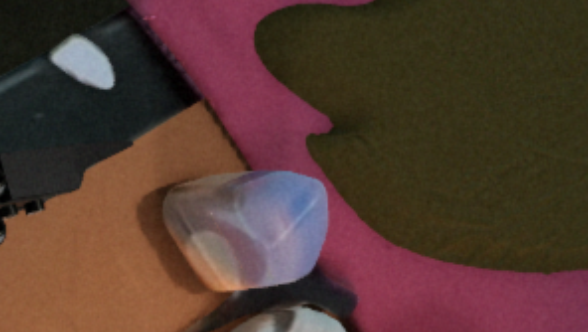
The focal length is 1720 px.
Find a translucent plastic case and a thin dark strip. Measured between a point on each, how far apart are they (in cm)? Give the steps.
Translucent plastic case: at (229, 275), depth ≈ 77.1 cm
Thin dark strip: at (239, 303), depth ≈ 79.2 cm
Difference across the image ≈ 1.6 cm
Depth difference = 79.2 - 77.1 = 2.1 cm
Distance = √(difference across the image² + depth difference²) = √(1.6² + 2.1²) = 2.6 cm
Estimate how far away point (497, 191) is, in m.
0.882
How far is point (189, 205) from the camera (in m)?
0.774
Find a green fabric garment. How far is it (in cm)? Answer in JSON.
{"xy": [565, 92], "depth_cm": 92.9}
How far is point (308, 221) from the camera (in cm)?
76.6
